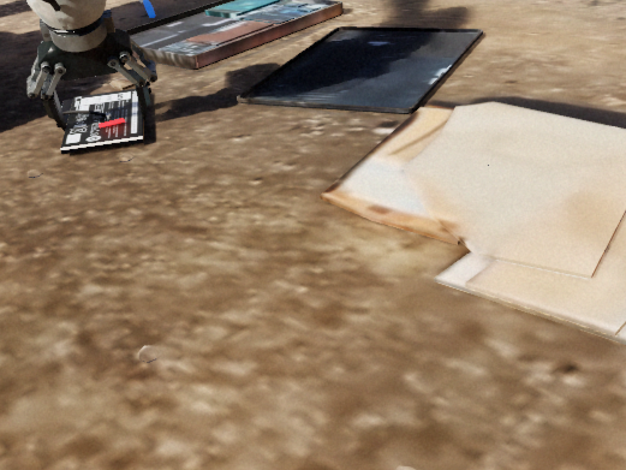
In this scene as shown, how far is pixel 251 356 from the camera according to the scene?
51.5 centimetres

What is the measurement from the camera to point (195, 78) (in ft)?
3.440

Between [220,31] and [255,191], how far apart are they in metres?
0.518

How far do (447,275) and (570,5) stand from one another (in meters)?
0.774

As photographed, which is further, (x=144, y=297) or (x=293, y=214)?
(x=293, y=214)

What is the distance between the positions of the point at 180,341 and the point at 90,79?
651 millimetres

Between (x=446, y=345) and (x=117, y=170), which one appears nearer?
(x=446, y=345)

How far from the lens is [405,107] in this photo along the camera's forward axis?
880 mm

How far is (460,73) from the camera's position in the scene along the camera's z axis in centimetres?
97.0

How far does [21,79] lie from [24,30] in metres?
0.309

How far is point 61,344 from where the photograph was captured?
0.544 meters

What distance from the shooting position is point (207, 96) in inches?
38.57

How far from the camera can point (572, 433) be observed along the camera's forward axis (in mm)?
434

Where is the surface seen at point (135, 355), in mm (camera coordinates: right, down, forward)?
(-115, 77, 527)

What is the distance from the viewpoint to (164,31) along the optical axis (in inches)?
48.73

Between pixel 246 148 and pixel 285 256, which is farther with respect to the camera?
pixel 246 148

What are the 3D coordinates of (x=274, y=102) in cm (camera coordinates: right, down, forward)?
(-4.3, -14.9, 92.4)

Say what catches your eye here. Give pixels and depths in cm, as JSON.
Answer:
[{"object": "dark laptop cover", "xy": [343, 75], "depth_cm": 99.9}, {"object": "cardboard sheet", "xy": [383, 189], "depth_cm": 70.3}, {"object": "beige cardboard panel", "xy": [624, 268], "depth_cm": 55.7}]
